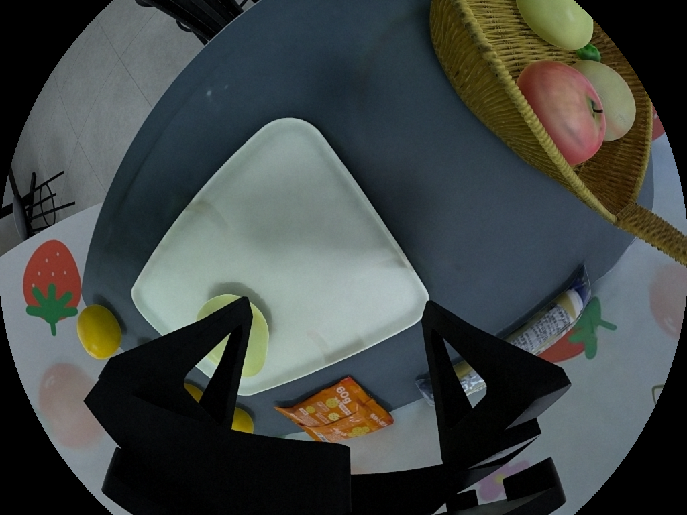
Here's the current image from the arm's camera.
In this picture, how far from the camera is the yellow fruit seen at (x=102, y=334)?
0.204 m
Can you see whether the orange snack bag seen at (x=331, y=409) or the wrapped biscuit roll seen at (x=544, y=335) is farther from the camera?
The orange snack bag
Which is the more distant of the spot at pixel (x=463, y=373) and the spot at pixel (x=251, y=369)?
The spot at pixel (x=463, y=373)
What is the depth value of the spot at pixel (x=208, y=364)?
0.278 m
For my depth test, please say which of the spot at pixel (x=536, y=364) and the spot at pixel (x=461, y=27) is the farther object.
The spot at pixel (x=461, y=27)
